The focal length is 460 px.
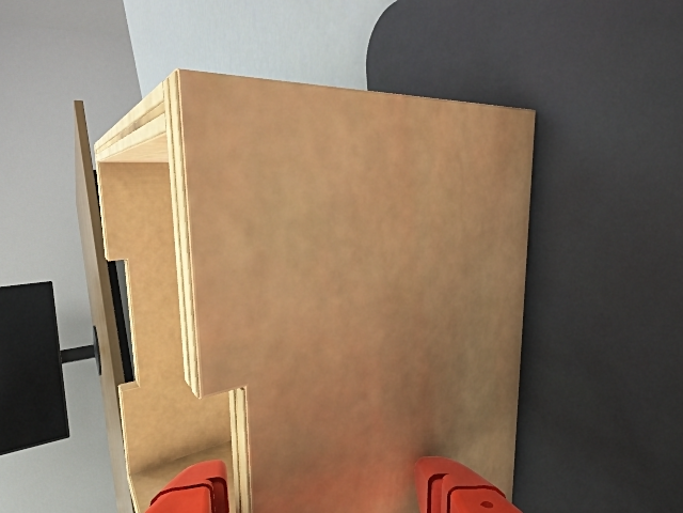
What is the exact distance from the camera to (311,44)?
0.526 ft

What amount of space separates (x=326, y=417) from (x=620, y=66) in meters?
0.072

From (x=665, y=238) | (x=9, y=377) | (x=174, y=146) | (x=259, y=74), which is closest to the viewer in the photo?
(x=174, y=146)

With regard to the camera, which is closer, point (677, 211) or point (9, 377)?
point (677, 211)

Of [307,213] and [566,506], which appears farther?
[566,506]

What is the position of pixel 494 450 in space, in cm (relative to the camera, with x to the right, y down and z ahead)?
(3.1, 3.9, 9.6)

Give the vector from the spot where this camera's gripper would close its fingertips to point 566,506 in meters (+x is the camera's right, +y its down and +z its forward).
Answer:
(0.044, 0.011, 0.013)

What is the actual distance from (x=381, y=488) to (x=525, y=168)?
2.47 inches

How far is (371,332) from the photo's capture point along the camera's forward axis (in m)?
0.071

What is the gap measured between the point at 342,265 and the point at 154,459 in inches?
5.64

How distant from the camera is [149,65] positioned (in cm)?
37.9

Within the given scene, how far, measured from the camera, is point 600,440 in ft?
0.281

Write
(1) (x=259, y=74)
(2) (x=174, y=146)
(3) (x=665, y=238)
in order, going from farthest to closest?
(1) (x=259, y=74)
(3) (x=665, y=238)
(2) (x=174, y=146)

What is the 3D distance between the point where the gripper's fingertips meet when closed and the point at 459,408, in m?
0.025

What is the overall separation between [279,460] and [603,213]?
6.6cm

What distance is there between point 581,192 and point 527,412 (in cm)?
4.6

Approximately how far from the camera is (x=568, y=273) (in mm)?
87

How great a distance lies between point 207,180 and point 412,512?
68 mm

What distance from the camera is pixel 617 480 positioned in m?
0.084

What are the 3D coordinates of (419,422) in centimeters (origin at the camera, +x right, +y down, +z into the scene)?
(1.3, 2.9, 8.1)

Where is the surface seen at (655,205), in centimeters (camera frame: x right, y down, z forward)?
(4.8, -0.8, 7.4)

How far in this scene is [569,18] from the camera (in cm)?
8.2

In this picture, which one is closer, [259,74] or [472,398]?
[472,398]

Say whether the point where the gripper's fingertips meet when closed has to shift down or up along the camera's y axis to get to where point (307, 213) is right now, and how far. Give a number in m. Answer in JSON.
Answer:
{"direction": "up", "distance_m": 0.043}

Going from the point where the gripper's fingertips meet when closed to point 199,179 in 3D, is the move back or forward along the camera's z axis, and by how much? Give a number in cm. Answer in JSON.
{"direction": "back", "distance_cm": 2.8}

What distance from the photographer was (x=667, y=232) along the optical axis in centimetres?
7.4

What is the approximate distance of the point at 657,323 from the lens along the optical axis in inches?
2.99
